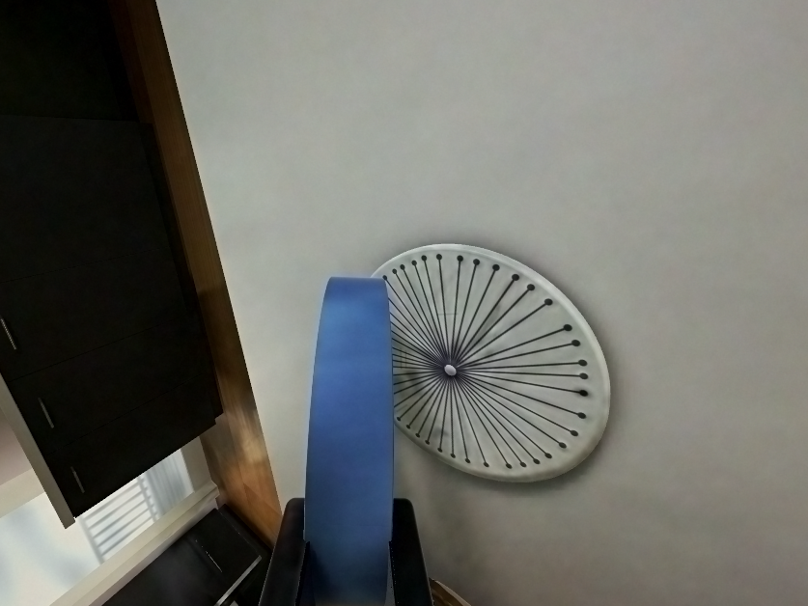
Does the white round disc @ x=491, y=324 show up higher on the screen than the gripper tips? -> Yes.
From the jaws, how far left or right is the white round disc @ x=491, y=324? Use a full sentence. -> The horizontal offset in the image from the tool tip to the white round disc @ x=491, y=324 is 5.0 cm to the right.
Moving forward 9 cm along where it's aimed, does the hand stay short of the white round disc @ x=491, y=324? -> No.
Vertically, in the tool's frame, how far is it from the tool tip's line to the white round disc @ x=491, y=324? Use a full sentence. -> On the wrist cam picture, the white round disc @ x=491, y=324 is away from where the fingers aim, vertically, by 3.7 cm up.
